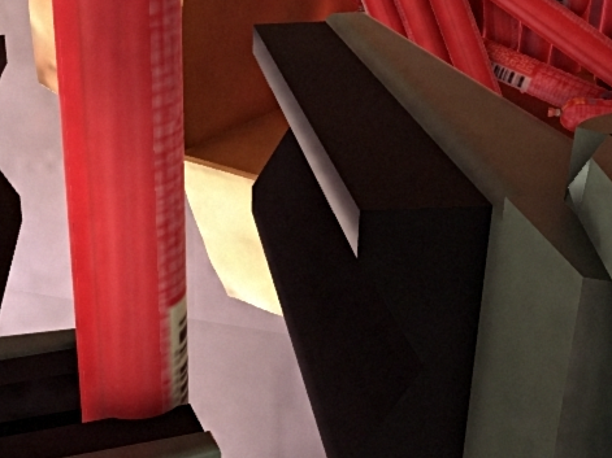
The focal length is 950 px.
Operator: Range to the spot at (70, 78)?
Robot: 12.3 cm
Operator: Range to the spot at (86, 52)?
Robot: 12.0 cm
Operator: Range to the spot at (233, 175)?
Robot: 46.5 cm
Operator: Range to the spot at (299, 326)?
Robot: 7.9 cm
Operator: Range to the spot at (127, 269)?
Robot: 13.3 cm
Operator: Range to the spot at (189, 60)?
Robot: 46.6 cm
